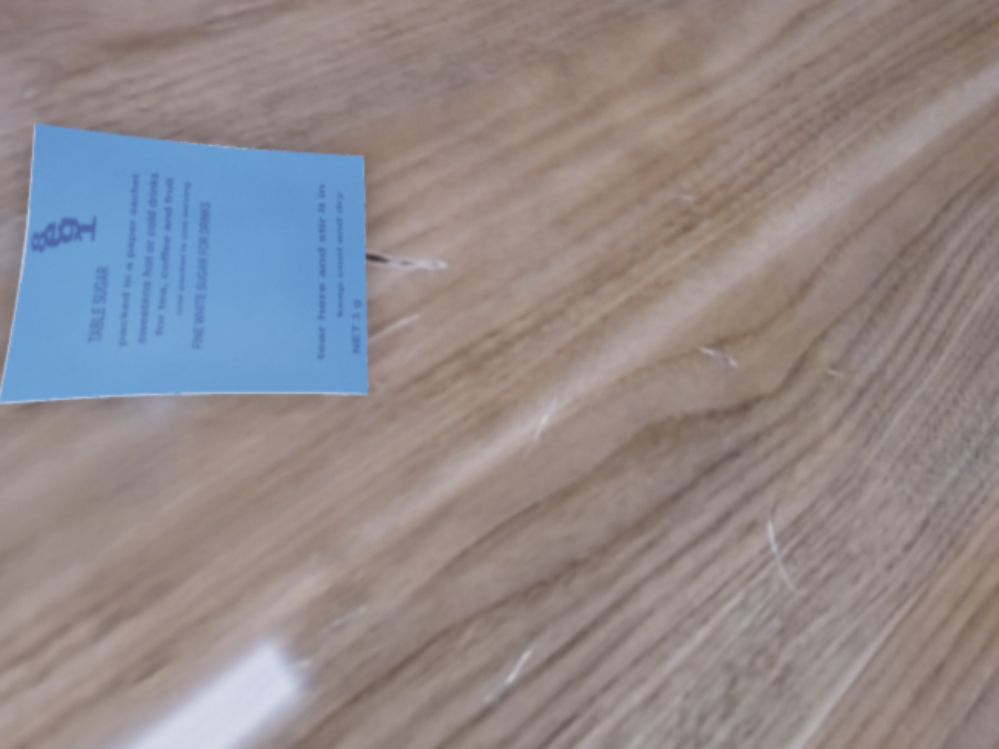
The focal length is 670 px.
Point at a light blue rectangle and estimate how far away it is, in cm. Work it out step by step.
Position in the image: (185, 234)
Edges: (182, 143), (182, 393)
Size in the image = 393 - 143 = 250 px
Real size ≈ 6.3 cm
Depth = focal length · real size / size in the image = 670 · 6.3 / 250 = 16.9 cm
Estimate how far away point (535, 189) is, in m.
0.203
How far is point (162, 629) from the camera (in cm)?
13.9
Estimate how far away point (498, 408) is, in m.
0.178
